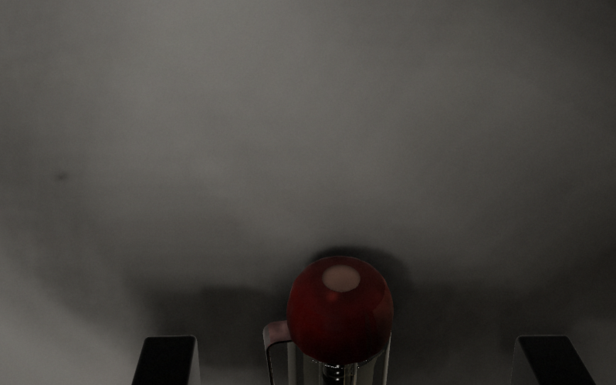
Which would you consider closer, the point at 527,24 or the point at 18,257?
the point at 527,24

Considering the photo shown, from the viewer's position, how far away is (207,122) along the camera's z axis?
10.6 centimetres

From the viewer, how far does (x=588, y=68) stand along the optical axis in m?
0.101

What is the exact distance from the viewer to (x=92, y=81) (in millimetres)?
102

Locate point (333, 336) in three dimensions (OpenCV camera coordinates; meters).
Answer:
(0.003, 0.020, 0.109)

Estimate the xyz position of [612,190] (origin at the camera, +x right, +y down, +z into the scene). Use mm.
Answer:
(43, 0, 113)

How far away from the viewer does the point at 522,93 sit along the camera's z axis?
10.4 cm

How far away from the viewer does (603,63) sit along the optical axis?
101mm

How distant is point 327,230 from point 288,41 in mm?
31

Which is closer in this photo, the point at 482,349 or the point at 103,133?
the point at 103,133

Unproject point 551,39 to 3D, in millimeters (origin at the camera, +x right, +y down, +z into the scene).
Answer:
(30, -19, 99)

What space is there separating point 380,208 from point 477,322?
2.9 cm

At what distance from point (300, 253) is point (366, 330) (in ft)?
0.057

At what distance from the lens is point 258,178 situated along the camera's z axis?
4.40 inches

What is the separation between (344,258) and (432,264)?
0.015 m

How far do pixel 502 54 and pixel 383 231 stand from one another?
0.032m

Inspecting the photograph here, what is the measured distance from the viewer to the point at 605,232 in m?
0.118

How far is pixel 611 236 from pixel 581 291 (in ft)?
0.038

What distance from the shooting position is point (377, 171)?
0.365 feet

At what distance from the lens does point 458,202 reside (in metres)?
0.115

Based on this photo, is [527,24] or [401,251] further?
[401,251]
